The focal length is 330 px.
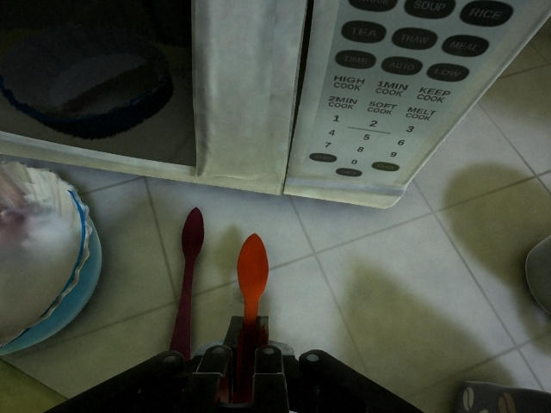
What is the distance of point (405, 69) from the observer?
0.436 feet

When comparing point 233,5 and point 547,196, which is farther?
point 547,196

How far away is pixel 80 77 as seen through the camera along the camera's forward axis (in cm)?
15.4

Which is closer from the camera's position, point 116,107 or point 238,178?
point 116,107

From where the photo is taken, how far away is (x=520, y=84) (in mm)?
340

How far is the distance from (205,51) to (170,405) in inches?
5.32

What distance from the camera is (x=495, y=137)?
31.0 cm

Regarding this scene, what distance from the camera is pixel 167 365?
0.132 meters

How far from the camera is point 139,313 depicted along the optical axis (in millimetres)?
231

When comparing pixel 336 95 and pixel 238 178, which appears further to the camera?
pixel 238 178

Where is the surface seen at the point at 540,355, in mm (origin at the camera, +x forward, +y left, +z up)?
(231, -184, -104)

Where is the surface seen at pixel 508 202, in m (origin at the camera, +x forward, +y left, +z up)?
(0.281, -0.198, 0.003)

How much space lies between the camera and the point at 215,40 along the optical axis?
0.110m

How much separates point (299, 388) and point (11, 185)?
0.224 meters

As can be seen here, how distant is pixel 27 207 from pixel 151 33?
7.36 inches

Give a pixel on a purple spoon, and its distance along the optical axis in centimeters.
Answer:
(184, 312), 22.7 centimeters

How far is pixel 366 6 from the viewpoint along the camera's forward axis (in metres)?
0.112

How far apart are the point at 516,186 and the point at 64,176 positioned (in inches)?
15.14
